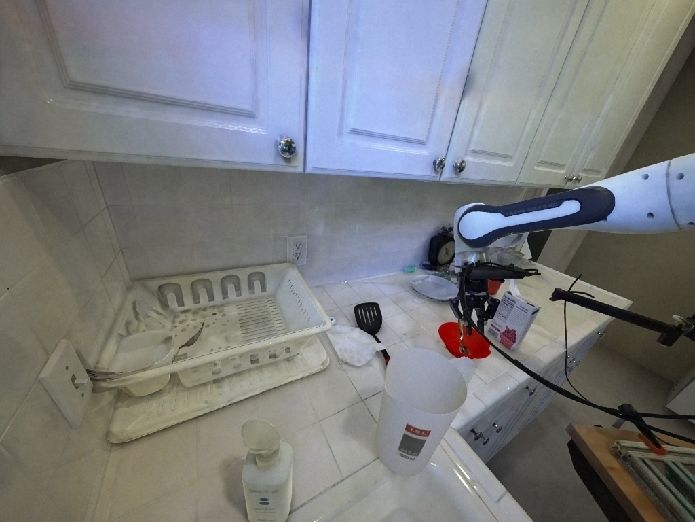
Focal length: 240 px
Compute the real length of the translucent white plastic container located at (438, 387).

about 22 cm

Which is at less depth: the translucent white plastic container located at (438, 387) or the crumpled paper towel located at (346, 338)?

the translucent white plastic container

Distance between the translucent white plastic container located at (438, 387) and the white soap bottle located at (269, 502) please

about 33 cm

How wide should I open the fingers to get around the translucent white plastic container located at (438, 387)?

about 12 cm

Who is nearer to the camera, the cabinet door located at (499, 71) or the white soap bottle located at (269, 502)?

the white soap bottle

